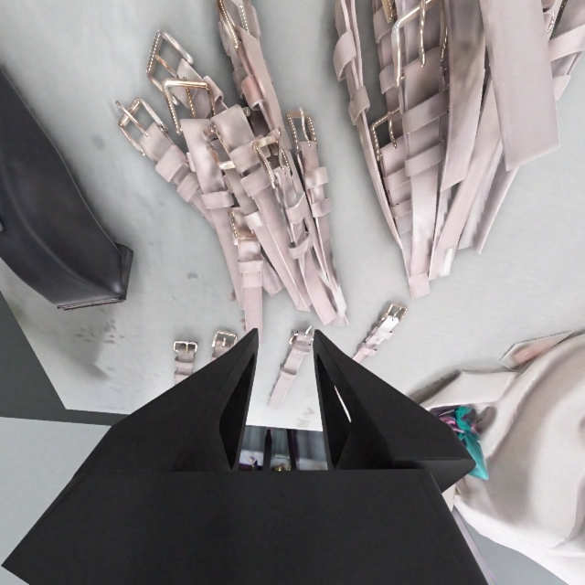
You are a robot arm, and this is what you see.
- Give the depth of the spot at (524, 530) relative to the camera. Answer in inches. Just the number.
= 8.8
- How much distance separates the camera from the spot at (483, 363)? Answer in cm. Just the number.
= 26.0
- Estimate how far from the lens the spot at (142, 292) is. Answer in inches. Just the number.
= 7.3
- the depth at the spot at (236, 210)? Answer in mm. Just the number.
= 136
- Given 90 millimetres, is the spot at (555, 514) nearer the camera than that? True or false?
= false
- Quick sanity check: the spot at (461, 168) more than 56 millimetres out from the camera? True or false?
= true
